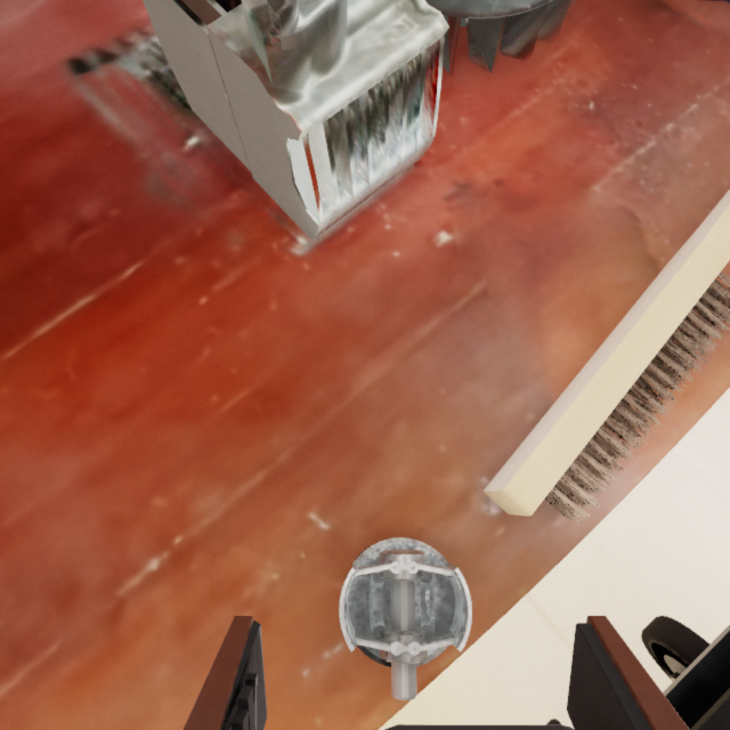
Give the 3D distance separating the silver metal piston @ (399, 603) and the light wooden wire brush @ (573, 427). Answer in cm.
10 cm
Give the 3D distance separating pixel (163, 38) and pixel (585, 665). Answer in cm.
29 cm
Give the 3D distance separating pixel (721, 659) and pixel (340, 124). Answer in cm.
86 cm
